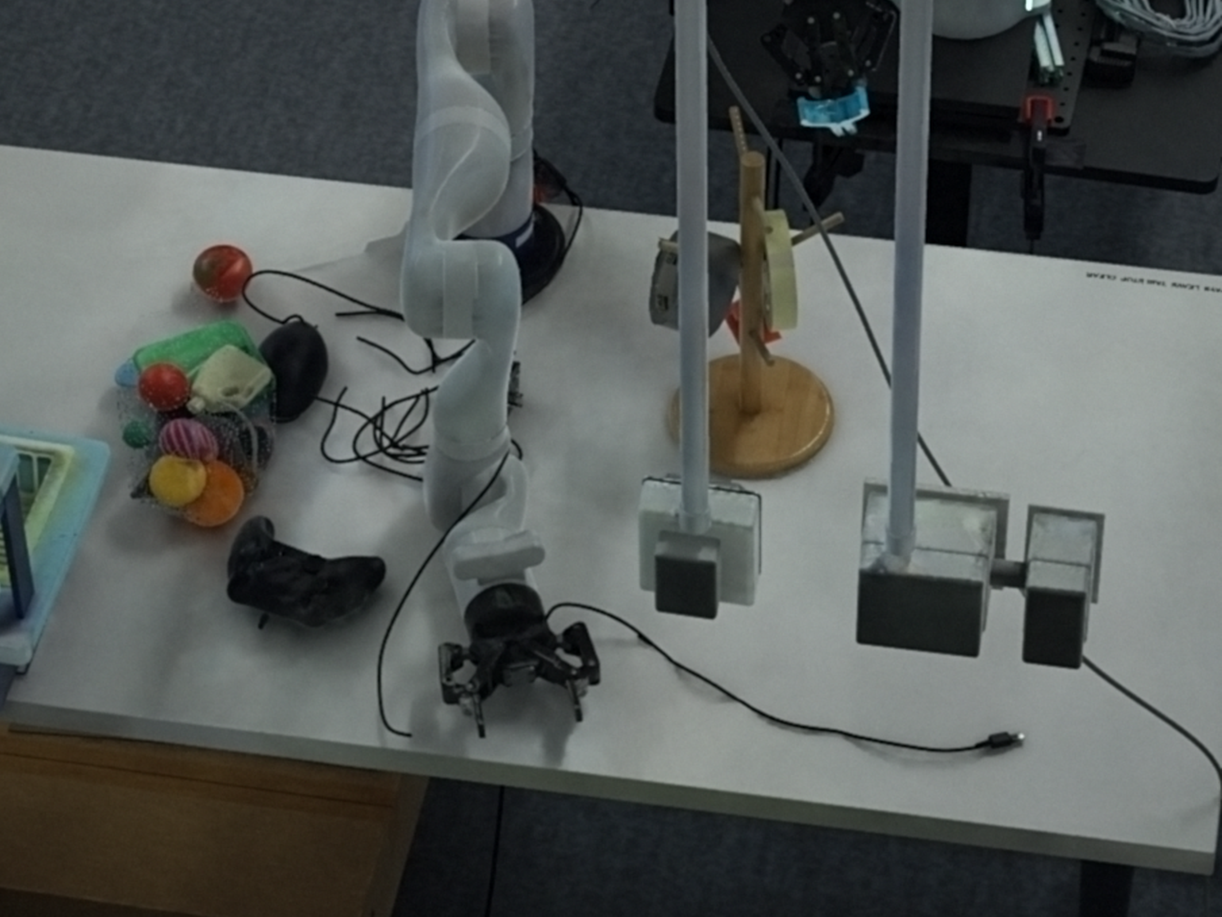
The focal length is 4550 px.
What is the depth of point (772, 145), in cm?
392.4
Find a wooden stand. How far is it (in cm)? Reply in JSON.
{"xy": [757, 405], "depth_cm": 451.9}
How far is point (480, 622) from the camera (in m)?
4.29
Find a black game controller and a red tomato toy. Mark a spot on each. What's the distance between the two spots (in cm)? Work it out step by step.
Black game controller: at (280, 586), depth ≈ 434.2 cm
Red tomato toy: at (221, 260), depth ≈ 465.6 cm
Gap across the image ≈ 33.5 cm
Depth gap = 465.6 - 434.2 = 31.4 cm
Distance = √(gap across the image² + depth gap²) = √(33.5² + 31.4²) = 45.9 cm
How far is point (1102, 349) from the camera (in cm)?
459.8
